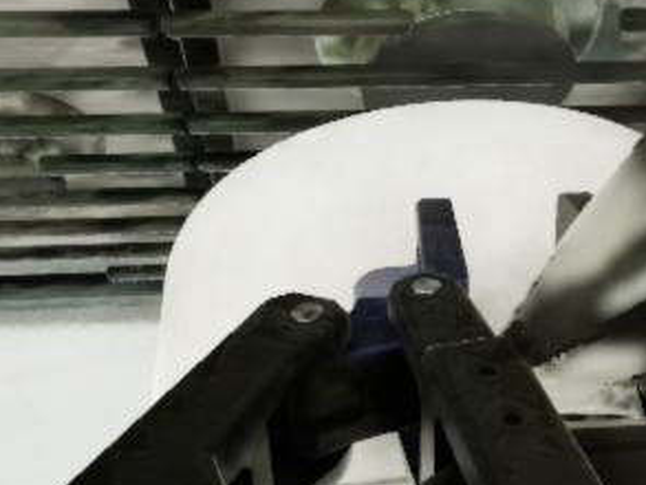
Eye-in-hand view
<question>Point column 512, row 153 further away than point column 93, row 190? Write 1 for yes and 0 for no.</question>
<answer>0</answer>
<question>please estimate depth for point column 314, row 446
I need it in cm. A rough figure will do.</question>
<answer>Roughly 13 cm from the viewpoint.</answer>
<question>Give me the depth of point column 591, row 67. I need it in cm. A rough figure will do.</question>
<answer>Estimated at 33 cm.</answer>
<question>What's the camera depth reading for point column 73, row 157, in cm? A rough figure will do.</question>
<answer>Looks like 39 cm.</answer>
<question>closer to camera: point column 274, row 450 or point column 91, row 386?</question>
<answer>Pretty sure it's point column 274, row 450.</answer>
